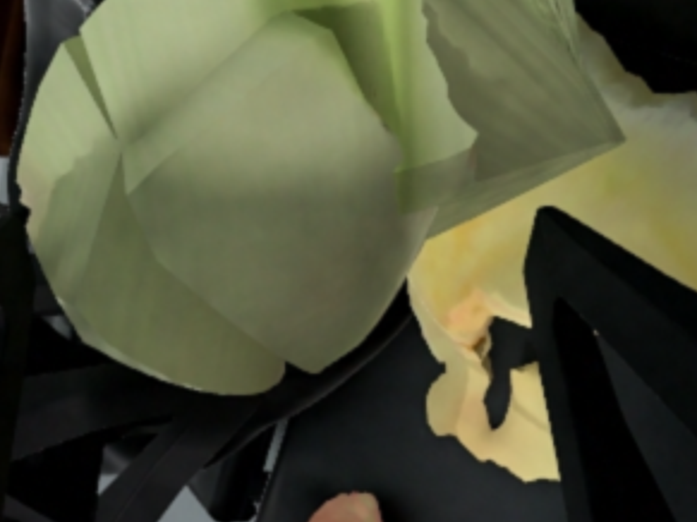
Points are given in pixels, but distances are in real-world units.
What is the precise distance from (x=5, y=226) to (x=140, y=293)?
0.02 metres

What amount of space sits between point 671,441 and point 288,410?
9.84 inches

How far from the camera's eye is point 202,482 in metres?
0.66

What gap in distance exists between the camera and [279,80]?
9.0 cm

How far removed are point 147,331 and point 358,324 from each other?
0.105 feet

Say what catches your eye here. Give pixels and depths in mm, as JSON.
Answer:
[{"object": "pale green towel", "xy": [389, 34], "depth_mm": 103}]

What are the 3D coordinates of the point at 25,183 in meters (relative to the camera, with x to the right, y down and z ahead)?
(-0.056, -0.012, 0.122)

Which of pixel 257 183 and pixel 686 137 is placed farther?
pixel 686 137

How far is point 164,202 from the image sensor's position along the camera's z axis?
0.10m

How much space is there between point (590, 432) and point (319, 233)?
0.157 feet

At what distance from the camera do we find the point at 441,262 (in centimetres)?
36.4

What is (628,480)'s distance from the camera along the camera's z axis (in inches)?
3.96

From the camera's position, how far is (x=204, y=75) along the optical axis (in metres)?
0.11

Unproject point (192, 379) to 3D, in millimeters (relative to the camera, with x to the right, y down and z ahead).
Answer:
(-25, 19, 120)

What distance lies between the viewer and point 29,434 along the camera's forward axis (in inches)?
5.18

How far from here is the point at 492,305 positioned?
0.33 meters

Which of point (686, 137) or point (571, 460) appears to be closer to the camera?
point (571, 460)
